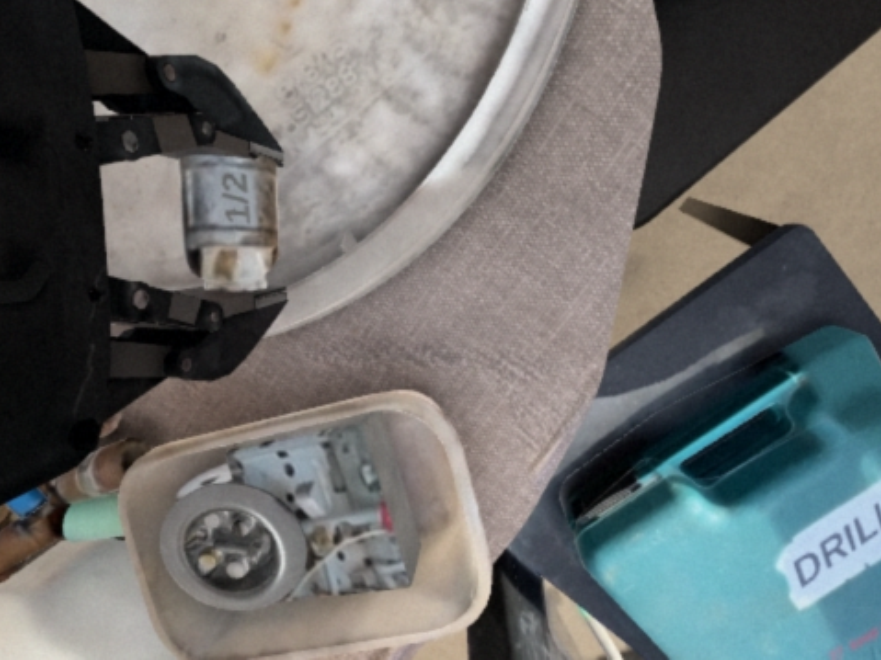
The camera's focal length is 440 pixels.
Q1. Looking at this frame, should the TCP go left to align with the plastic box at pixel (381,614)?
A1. no

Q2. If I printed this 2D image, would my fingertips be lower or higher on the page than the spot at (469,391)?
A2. higher

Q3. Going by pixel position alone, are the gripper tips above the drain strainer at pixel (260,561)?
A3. yes

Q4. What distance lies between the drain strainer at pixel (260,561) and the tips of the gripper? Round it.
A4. 16 centimeters

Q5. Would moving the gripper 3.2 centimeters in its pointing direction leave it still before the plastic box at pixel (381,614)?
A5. no

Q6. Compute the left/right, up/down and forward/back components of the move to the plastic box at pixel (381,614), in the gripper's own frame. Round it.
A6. right 4 centimeters, then down 17 centimeters, then forward 2 centimeters

